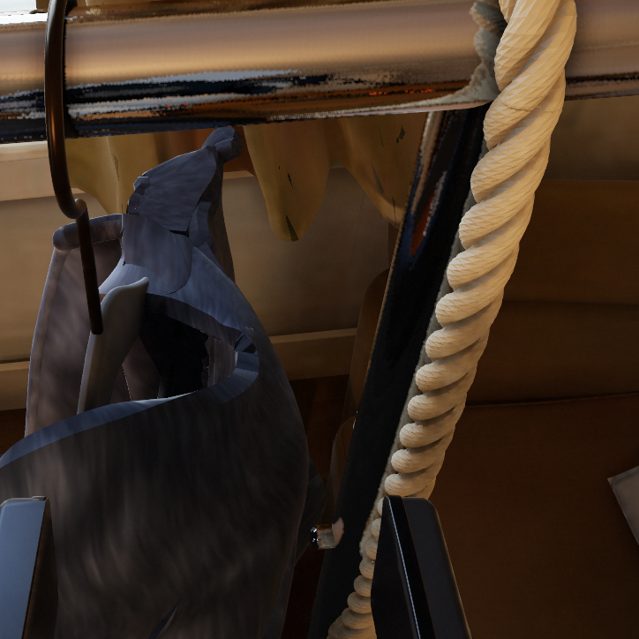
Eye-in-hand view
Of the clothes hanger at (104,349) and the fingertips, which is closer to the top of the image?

the clothes hanger at (104,349)

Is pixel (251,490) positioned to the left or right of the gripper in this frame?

right

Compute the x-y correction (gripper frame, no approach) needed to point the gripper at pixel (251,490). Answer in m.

right 0.010 metres, down 0.055 metres

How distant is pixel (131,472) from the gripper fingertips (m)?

about 0.058 metres

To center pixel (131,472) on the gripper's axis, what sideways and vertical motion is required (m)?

left 0.015 metres, down 0.032 metres

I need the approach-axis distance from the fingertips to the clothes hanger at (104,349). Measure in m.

about 0.084 metres

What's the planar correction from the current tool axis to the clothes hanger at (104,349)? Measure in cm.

left 2.3 centimetres, down 3.1 centimetres

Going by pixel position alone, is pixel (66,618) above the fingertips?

no

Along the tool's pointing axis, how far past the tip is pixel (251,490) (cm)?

about 6.4 centimetres

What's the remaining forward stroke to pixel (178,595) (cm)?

about 3.9 centimetres

